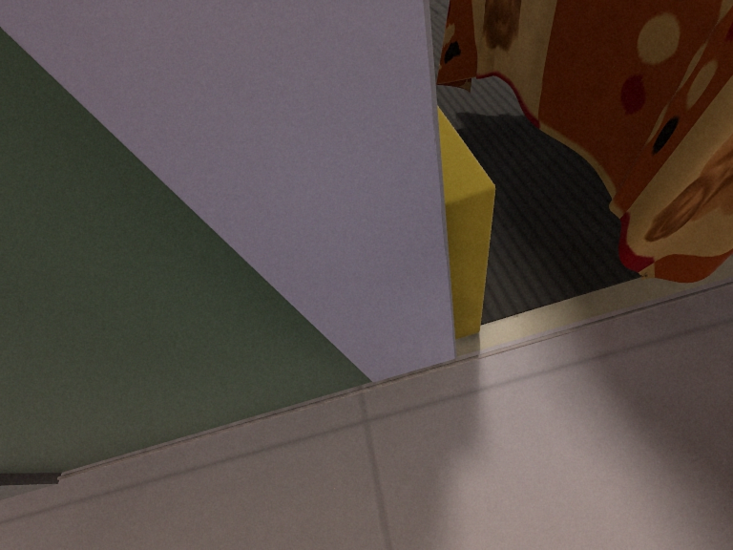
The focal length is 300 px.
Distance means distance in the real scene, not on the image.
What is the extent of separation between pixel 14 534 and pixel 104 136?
0.646m

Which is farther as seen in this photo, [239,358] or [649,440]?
[649,440]

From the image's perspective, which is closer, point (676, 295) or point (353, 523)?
point (353, 523)

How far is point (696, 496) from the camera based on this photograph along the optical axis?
266 mm

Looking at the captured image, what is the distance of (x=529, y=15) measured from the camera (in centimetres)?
36.1

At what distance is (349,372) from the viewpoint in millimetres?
348

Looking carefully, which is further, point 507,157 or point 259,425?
point 507,157

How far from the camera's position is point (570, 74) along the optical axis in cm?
31.8

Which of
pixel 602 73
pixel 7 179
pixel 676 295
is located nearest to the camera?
pixel 7 179

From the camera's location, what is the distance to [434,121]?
0.393 ft

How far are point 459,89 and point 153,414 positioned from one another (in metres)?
0.815

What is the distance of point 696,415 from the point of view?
29.4 centimetres

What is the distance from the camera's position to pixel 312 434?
38.0cm

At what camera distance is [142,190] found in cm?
12.2

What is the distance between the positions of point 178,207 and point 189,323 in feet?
0.335

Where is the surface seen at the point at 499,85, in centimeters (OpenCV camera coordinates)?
(29.1, -41.3, 65.7)

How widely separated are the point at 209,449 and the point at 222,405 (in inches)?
4.31

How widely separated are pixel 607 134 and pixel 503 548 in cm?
41.4

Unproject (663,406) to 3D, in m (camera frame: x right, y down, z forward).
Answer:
(0.300, 0.132, 0.304)

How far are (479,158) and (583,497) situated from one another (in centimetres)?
50.4

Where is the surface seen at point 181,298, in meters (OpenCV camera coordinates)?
(-0.111, 0.014, 0.181)

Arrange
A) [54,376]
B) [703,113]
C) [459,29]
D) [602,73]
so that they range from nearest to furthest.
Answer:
[703,113] < [54,376] < [602,73] < [459,29]

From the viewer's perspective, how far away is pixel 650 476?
280mm
